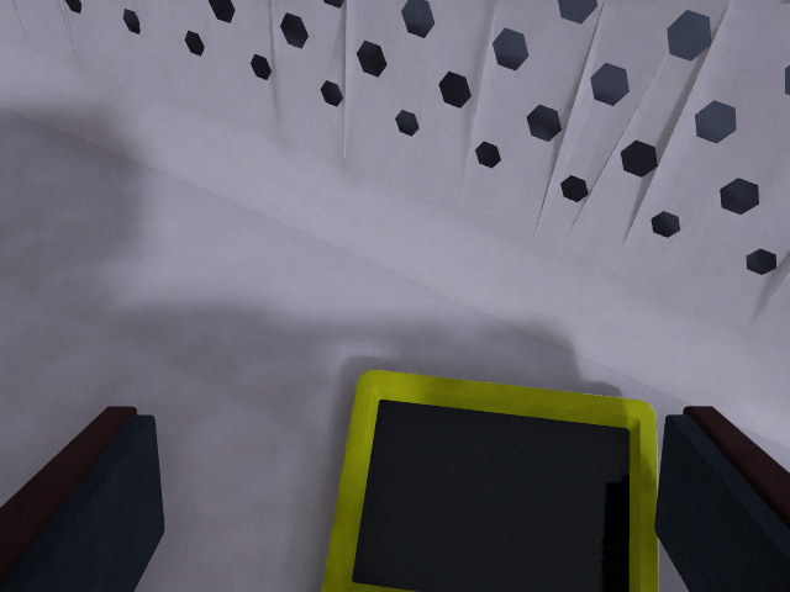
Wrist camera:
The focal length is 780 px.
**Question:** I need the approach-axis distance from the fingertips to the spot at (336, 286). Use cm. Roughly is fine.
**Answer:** Roughly 4 cm

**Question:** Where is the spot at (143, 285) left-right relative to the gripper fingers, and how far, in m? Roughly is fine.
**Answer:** Left: 0.05 m

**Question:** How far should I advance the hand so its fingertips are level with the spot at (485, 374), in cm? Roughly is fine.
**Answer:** Roughly 2 cm

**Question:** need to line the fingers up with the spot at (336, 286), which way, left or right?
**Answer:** Left

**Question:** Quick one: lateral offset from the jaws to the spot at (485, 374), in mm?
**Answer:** Right: 15 mm

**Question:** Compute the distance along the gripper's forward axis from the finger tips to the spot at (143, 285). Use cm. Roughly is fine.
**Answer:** Roughly 4 cm

